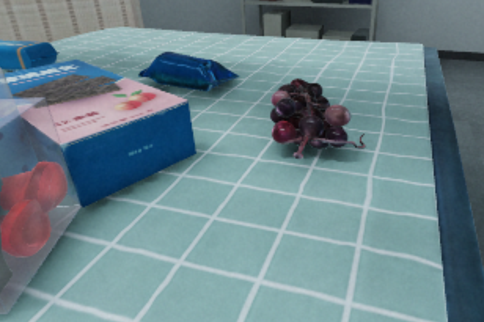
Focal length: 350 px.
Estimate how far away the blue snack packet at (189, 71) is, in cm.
45.1
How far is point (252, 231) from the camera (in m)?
0.22
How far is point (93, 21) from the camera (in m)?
1.00
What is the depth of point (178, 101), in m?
0.28
